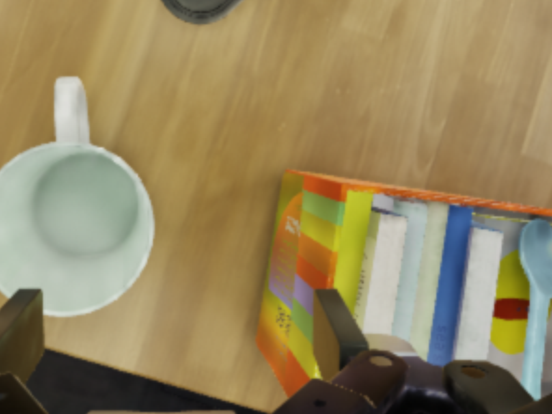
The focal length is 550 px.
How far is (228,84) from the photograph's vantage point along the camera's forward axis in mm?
316

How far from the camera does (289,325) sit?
0.286 m

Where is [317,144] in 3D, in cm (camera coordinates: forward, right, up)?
(33.3, 2.4, 3.9)

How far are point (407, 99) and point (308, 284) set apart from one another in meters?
0.143

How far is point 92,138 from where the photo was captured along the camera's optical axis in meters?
0.301

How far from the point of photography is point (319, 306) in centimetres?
16.7

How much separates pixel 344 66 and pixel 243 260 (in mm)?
131

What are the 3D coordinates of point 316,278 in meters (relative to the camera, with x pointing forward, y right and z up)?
(0.258, 0.016, -0.031)

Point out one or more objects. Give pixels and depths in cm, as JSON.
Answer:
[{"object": "light blue spoon", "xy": [534, 243], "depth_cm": 33.3}, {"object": "white cylindrical container", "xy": [41, 200], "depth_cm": 29.5}]

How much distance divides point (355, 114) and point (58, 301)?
19.9 cm

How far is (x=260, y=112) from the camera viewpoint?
323 mm

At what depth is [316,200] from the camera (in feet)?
0.887

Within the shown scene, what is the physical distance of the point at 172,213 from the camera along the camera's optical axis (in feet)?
1.043

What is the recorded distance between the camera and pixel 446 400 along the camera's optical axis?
0.129m

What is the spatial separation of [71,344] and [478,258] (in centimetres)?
21.8
